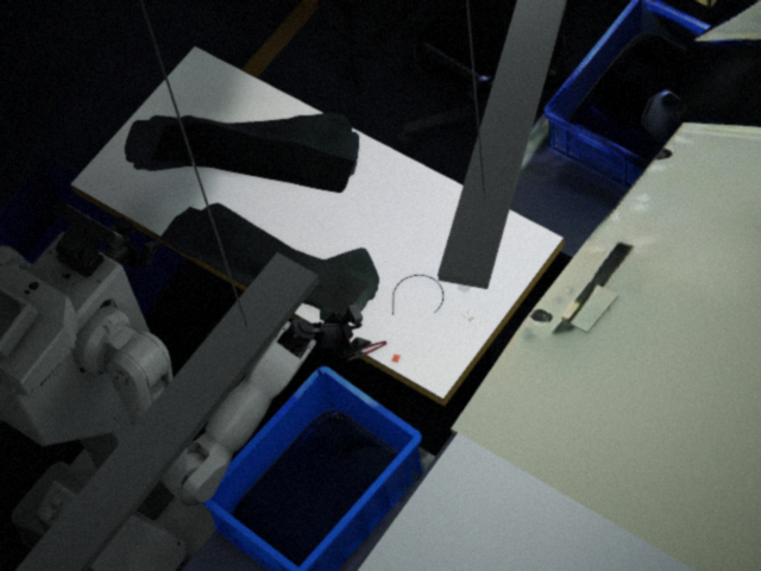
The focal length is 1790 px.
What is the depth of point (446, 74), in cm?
536.3
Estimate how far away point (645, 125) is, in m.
4.937
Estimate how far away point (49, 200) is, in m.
5.697
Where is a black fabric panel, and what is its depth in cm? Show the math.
Pixel: (331, 168)
Endpoints: (261, 177), (270, 139)
Apparent span = sqrt((270 - 261)**2 + (177 - 139)**2) = 39 px
Real span ~ 11.0 cm
Depth = focal length * real span / apparent span = 1790 * 11.0 / 39 = 504.9 cm
